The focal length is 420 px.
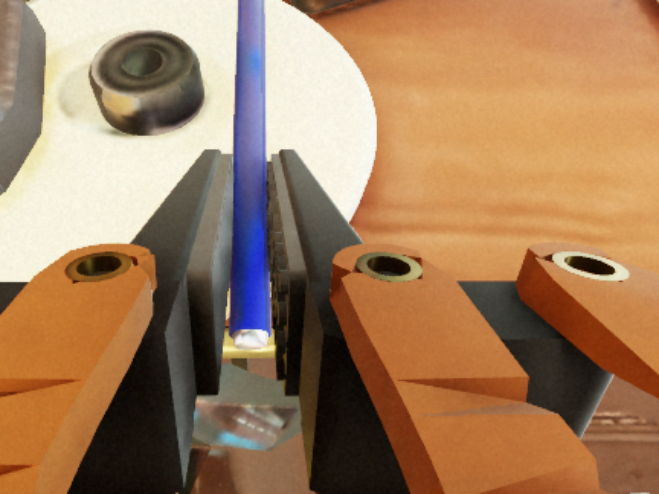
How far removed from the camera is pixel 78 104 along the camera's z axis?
122 mm

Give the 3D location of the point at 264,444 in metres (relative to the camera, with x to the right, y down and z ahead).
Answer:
(-0.124, 0.355, 0.726)

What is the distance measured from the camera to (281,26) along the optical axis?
6.26 inches

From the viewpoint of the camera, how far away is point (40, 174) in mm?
111

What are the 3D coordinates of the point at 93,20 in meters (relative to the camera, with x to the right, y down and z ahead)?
(-0.089, -0.084, 0.146)

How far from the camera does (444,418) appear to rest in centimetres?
2.4

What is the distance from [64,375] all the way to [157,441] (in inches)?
0.79

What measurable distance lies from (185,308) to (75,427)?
0.082ft

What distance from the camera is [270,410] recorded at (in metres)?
0.66

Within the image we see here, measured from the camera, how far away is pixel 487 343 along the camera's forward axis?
31mm

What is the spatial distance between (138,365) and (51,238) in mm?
91

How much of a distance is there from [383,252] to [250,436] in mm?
728

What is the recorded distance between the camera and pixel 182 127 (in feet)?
0.41

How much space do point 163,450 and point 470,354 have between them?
0.03 m

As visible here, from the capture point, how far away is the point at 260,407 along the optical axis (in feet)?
2.06

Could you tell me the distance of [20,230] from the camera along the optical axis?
0.336ft

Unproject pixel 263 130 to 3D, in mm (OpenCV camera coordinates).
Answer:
(-20, -31, 114)
